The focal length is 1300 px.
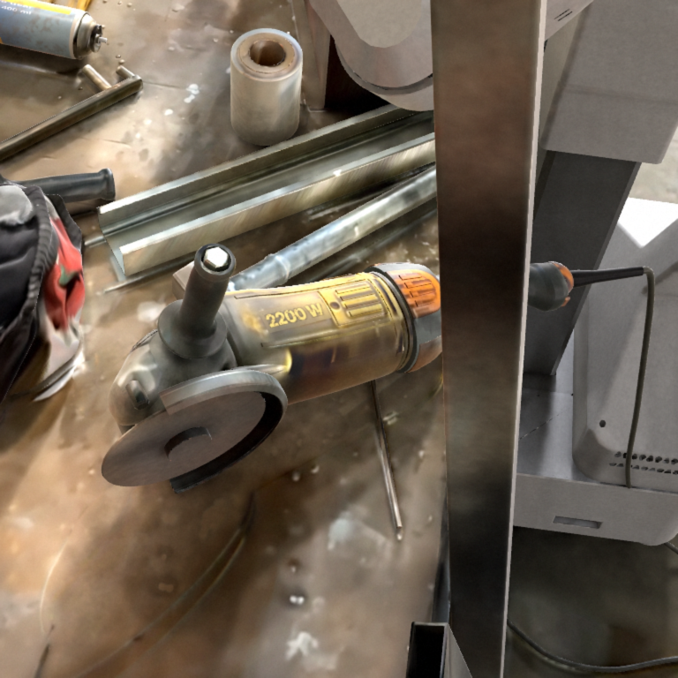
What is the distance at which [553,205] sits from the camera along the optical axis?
1741 millimetres

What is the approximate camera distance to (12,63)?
58.63 inches

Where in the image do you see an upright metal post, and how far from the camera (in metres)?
[477, 241], 0.726 metres

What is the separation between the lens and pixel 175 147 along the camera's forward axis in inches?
56.65

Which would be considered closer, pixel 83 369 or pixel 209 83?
pixel 83 369

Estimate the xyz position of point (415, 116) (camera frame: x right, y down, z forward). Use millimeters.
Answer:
(87, -254, 1483)

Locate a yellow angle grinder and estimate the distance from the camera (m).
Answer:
[215, 394], 1.061 m

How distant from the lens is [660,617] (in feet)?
7.054

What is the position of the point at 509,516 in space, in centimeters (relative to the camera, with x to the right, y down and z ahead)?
(13.4, 14.0, 102.0)

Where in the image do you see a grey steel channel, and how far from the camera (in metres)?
(222, 191), 1.408 metres

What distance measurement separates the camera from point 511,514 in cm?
104.8

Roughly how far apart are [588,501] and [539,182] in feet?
1.929

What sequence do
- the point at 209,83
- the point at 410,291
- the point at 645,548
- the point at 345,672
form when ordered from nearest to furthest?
the point at 345,672, the point at 410,291, the point at 209,83, the point at 645,548

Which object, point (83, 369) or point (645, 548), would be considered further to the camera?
point (645, 548)

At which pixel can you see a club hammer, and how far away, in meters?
(389, 206), 1.376 meters

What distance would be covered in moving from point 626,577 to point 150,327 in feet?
3.859

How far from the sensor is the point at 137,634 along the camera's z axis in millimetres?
1144

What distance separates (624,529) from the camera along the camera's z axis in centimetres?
212.1

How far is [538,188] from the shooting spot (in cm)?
172.5

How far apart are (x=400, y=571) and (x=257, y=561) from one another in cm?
13.1

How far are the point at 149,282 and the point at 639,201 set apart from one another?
1.089 metres
